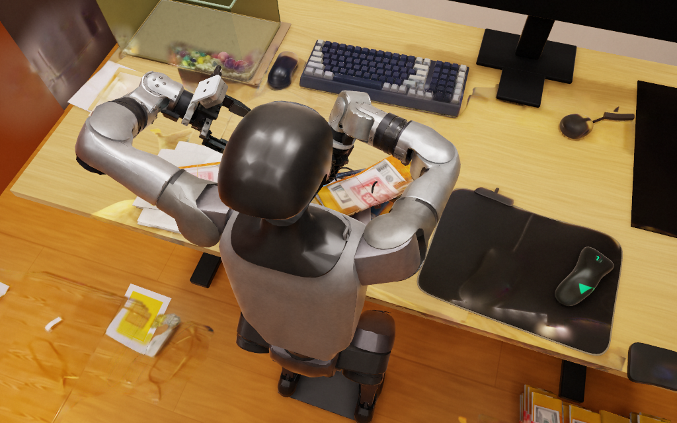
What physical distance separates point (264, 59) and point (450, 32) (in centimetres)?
48.5

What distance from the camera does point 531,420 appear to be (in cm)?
144.9

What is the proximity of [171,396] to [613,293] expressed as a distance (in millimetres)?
1318

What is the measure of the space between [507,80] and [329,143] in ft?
2.67

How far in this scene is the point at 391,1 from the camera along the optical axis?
84.16 inches

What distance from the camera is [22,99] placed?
6.644ft

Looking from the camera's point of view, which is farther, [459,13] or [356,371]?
[459,13]

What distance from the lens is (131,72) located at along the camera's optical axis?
1287 millimetres

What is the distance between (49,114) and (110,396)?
123.9cm

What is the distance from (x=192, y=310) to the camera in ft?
5.85

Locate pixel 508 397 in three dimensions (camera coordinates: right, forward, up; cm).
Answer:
(53.3, 161.6, -58.2)

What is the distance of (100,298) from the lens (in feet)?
5.96

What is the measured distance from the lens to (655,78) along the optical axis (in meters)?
1.24

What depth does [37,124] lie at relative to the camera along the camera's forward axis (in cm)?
213.1

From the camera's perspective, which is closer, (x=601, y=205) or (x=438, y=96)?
(x=601, y=205)

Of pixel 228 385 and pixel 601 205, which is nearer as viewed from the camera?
pixel 601 205

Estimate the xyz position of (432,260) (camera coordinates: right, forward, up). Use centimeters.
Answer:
(18.4, 101.0, -9.6)
